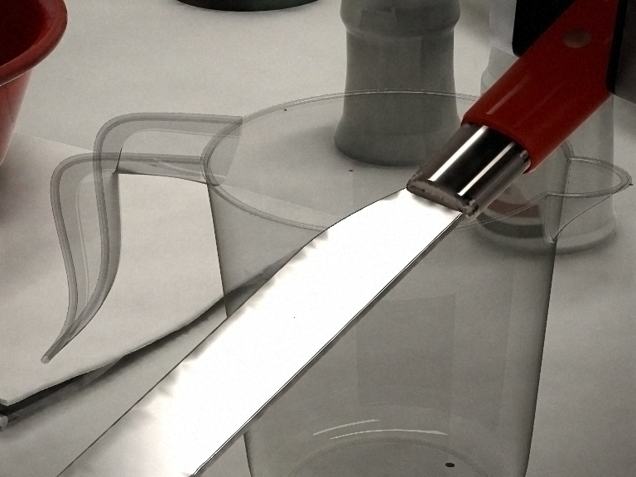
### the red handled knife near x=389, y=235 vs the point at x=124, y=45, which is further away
the point at x=124, y=45

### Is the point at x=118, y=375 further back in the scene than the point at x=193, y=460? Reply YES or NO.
YES

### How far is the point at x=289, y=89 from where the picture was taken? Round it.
approximately 29 in

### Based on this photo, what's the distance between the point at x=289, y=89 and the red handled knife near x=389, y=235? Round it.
approximately 17 in

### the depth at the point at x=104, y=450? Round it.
approximately 11 in

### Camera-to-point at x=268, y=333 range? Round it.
approximately 11 in

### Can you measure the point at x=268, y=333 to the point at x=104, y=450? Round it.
approximately 1 in

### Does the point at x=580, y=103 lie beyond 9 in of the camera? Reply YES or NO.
YES

